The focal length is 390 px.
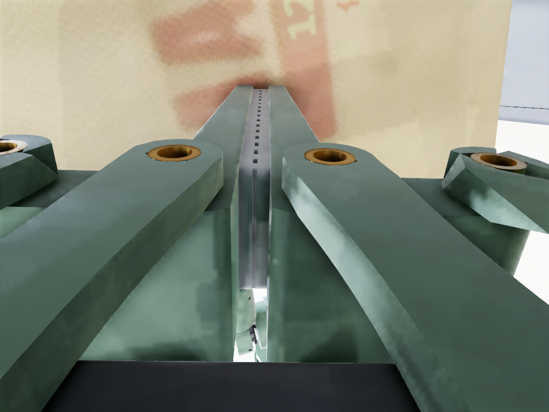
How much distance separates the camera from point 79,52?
0.098m

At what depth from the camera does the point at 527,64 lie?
0.682 feet

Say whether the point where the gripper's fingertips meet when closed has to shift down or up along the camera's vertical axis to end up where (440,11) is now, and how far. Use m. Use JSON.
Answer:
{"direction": "up", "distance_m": 0.037}

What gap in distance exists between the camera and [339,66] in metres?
0.123

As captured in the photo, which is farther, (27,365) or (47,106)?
(47,106)

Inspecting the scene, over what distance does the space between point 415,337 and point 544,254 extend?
6.357ft

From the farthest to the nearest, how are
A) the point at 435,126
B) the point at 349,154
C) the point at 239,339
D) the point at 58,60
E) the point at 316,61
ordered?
1. the point at 239,339
2. the point at 435,126
3. the point at 316,61
4. the point at 58,60
5. the point at 349,154

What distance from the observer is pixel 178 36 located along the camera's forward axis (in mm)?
104

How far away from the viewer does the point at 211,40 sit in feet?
0.352

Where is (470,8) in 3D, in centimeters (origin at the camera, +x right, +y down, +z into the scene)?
(6.4, -6.4, 12.8)

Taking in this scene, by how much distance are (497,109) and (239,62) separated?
0.337ft

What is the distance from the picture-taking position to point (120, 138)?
0.361 feet

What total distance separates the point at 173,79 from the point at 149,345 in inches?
3.10

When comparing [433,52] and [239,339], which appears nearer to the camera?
[433,52]

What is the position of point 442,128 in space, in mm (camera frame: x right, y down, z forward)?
(62, -29, 146)

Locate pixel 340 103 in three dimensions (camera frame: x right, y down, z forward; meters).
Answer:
(0.022, -0.033, 0.129)

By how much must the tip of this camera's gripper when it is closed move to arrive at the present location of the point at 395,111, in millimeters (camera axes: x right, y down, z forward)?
(46, -8, 17)

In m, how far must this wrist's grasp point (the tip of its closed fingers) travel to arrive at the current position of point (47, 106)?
0.057

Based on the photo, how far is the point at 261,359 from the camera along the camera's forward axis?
522 mm

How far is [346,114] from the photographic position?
13.1 centimetres

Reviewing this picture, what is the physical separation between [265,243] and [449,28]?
4.30 inches

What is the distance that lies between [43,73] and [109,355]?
78 millimetres

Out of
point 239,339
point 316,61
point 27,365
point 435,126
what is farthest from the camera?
point 239,339

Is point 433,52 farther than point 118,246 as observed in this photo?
Yes

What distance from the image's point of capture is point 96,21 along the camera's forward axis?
0.096 meters

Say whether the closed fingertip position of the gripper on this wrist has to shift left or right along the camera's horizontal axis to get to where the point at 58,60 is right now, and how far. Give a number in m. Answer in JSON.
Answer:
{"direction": "left", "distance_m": 0.049}
